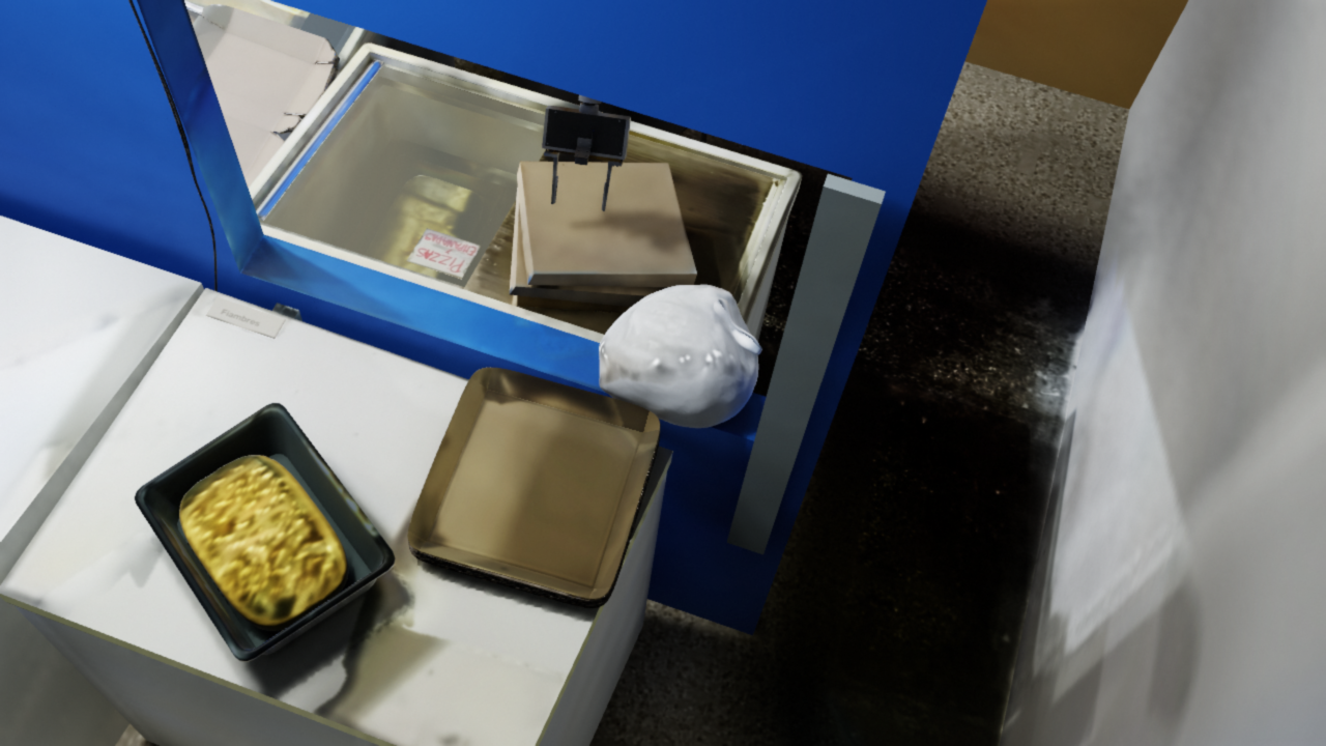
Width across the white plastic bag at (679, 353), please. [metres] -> 0.28 m.
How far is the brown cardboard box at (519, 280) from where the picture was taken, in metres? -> 2.59 m.
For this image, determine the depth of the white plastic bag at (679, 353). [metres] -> 2.38 m.
